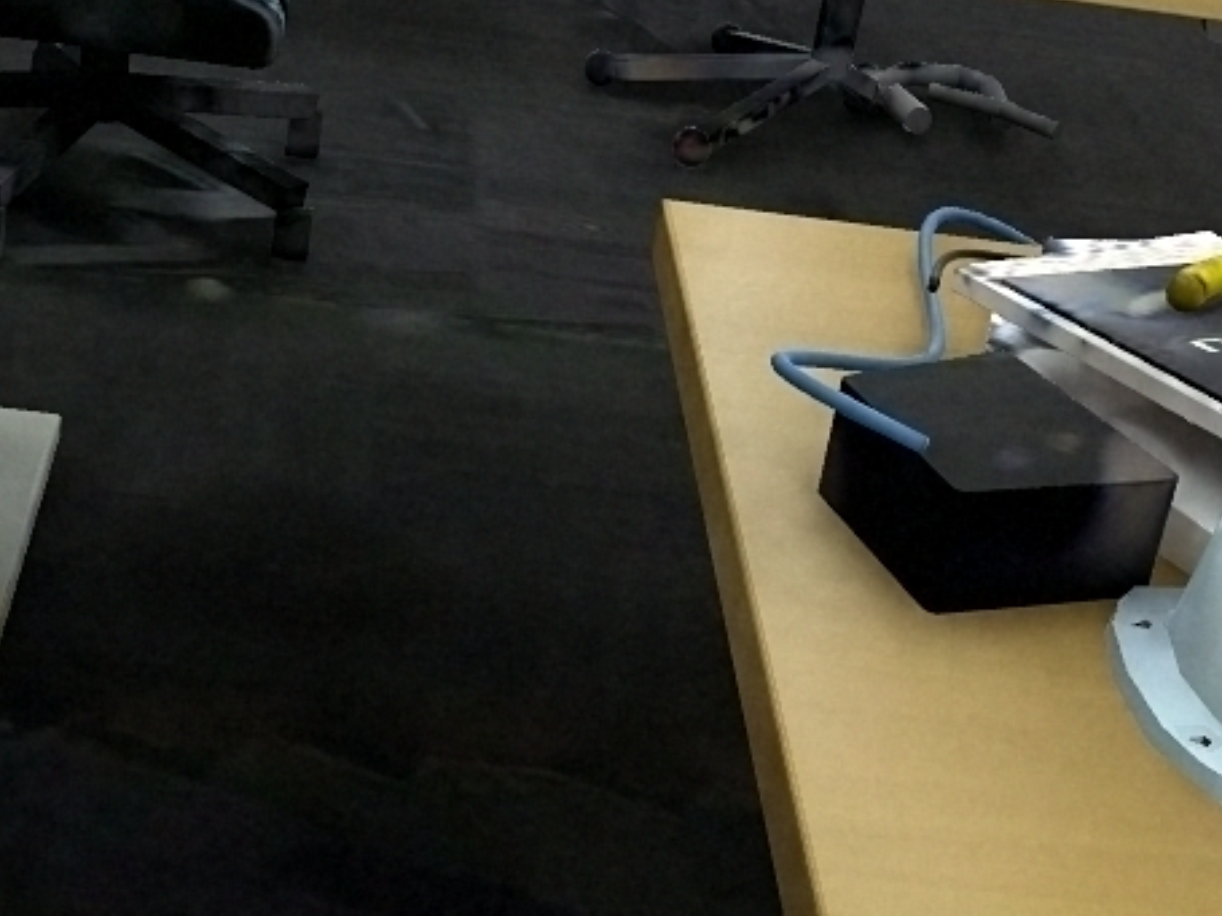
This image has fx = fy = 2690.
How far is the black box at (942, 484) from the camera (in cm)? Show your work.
True size ≈ 13.2 cm
Opposite edges: (819, 495), (1168, 465)
Apparent size = √((1168 − 819)² + (495 − 465)²) = 350 px
Distance = focal length × true size ÷ apparent size = 2690 × 13.2 ÷ 350 = 101.5 cm
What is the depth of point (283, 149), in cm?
331.2
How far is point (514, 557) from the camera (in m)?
2.40
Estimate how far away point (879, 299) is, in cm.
125.9
